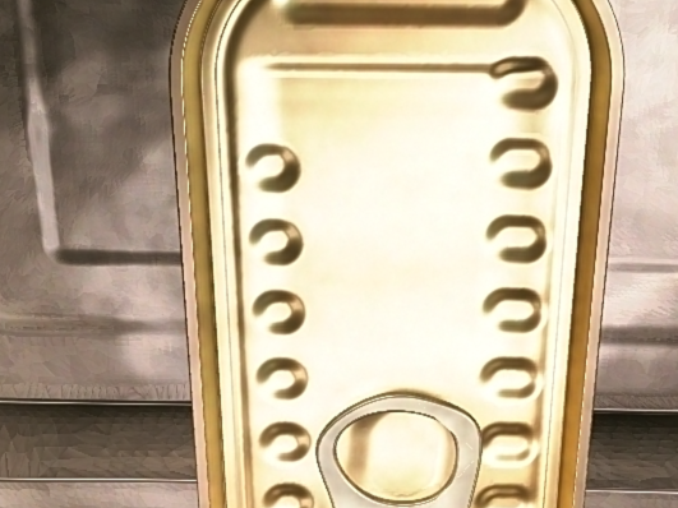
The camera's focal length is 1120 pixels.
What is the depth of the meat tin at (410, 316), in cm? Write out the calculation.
Physical size ≈ 5.4 cm
Edge pixels: (185, 316), (602, 316)
Size in the image = 602 − 185 = 417 px
Depth = focal length × physical size / size in the image = 1120 × 5.4 / 417 = 14.5 cm
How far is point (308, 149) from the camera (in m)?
0.141
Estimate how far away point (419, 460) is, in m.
0.159
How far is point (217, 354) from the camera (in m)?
0.152
